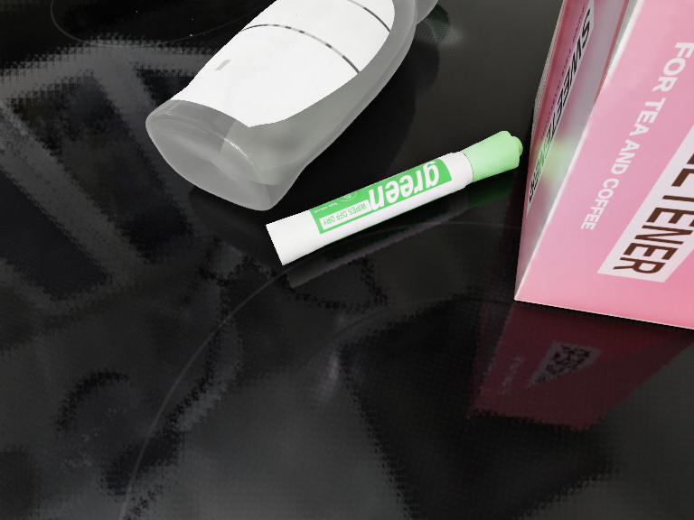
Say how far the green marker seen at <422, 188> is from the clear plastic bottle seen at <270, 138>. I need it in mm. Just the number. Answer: 68
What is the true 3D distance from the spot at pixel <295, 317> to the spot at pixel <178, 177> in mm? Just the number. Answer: 109
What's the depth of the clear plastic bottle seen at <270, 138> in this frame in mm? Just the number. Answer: 189
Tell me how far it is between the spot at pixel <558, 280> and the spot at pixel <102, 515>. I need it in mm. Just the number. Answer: 177
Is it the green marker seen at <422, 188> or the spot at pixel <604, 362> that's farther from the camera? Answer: green marker seen at <422, 188>
